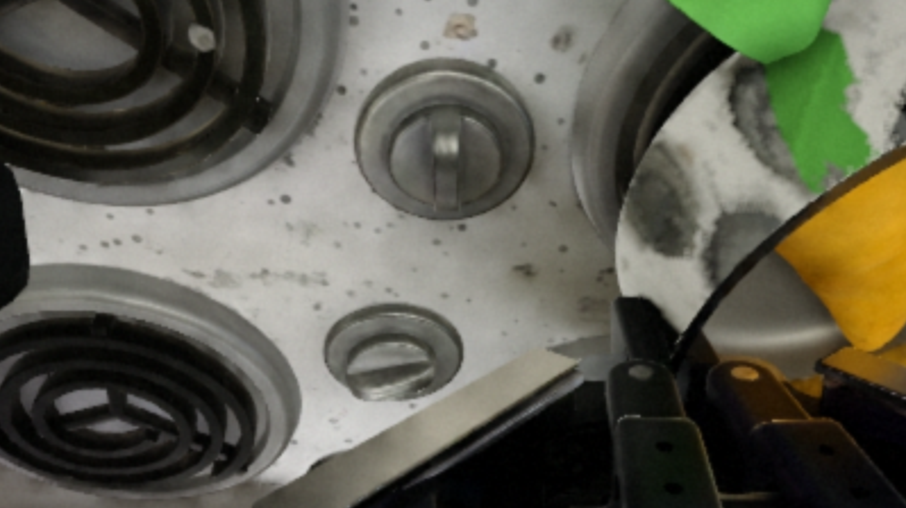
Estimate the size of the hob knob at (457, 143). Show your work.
Real size ≈ 3.4 cm
Edges: (406, 195), (485, 116)
Apparent size = sqrt((485 - 406)^2 + (195 - 116)^2) = 112 px
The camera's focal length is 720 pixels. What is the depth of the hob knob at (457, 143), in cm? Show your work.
Depth = focal length * real size / apparent size = 720 * 3.4 / 112 = 21.9 cm
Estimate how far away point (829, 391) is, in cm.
12.1
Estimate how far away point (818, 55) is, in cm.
13.7
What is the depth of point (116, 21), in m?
0.17
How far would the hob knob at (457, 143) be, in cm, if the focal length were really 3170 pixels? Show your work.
Depth = focal length * real size / apparent size = 3170 * 3.4 / 112 = 96.2 cm
